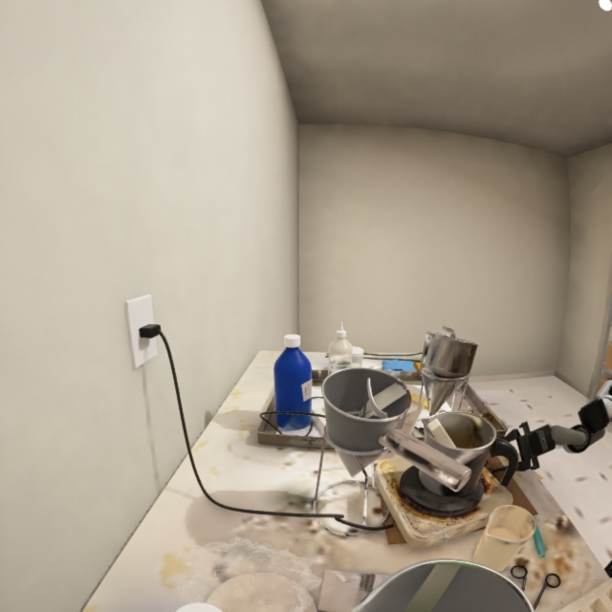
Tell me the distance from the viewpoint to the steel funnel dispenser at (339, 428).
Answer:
Approximately 39.2 cm.
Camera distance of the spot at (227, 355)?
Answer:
I'd say 95.9 cm.
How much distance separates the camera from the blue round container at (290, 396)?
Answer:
70.2 cm, roughly.
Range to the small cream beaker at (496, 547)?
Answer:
Its depth is about 26.7 cm.
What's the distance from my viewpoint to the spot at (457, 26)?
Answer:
The camera is 105.7 cm from the spot at (457, 26).
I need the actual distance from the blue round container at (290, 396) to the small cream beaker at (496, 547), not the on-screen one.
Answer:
They're about 53.4 cm apart.
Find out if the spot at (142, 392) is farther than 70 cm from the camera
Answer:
No.
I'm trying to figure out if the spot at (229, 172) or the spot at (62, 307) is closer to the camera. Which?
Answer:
The spot at (62, 307) is closest.
